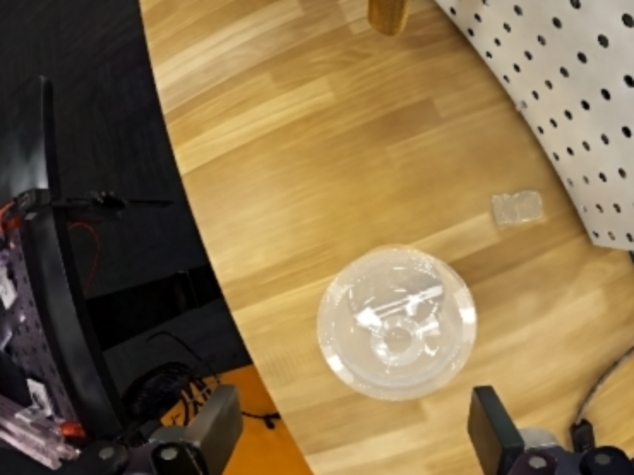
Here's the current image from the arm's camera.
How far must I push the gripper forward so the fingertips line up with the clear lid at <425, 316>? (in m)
0.058 m.

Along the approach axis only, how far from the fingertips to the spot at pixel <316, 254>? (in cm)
17.7 cm.

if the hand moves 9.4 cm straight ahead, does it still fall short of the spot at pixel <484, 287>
Yes.

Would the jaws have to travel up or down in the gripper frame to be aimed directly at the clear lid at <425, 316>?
Up.

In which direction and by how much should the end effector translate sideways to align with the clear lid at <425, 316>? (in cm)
3.6 cm to the right.

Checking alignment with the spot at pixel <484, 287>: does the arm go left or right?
Right.

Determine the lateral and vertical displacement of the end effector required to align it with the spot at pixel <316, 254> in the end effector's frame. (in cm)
3.6 cm to the left and 2.5 cm up.

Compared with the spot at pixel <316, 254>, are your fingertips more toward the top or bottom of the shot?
Bottom.

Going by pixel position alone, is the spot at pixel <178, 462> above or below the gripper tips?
Below.

